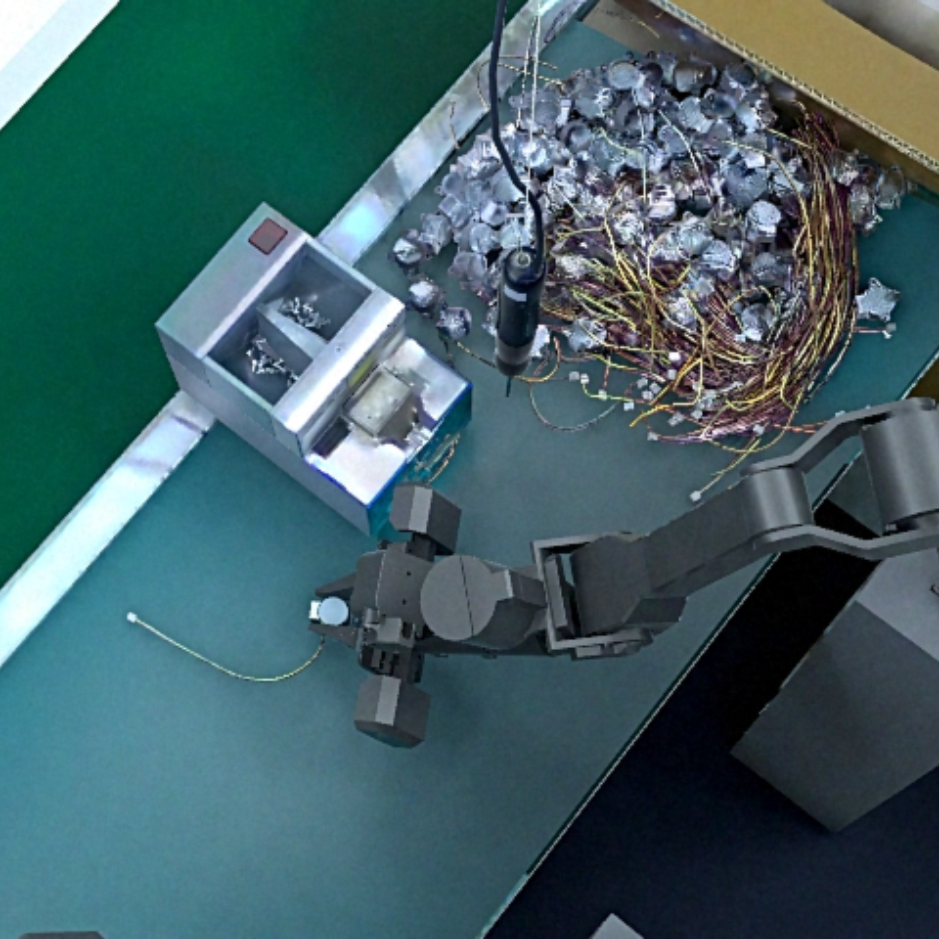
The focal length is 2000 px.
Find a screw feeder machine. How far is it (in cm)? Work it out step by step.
Position in the image: (347, 349)
Edge pixels: (199, 272), (435, 463)
Size in pixels = sqrt((435 - 199)^2 + (463 - 272)^2) = 304 px
Actual size ≈ 23.3 cm
Distance = focal length * actual size / size in pixels = 2000 * 23.3 / 304 = 153.3 cm
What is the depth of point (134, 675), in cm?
153.0
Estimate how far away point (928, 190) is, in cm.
159.9
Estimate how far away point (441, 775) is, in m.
1.49
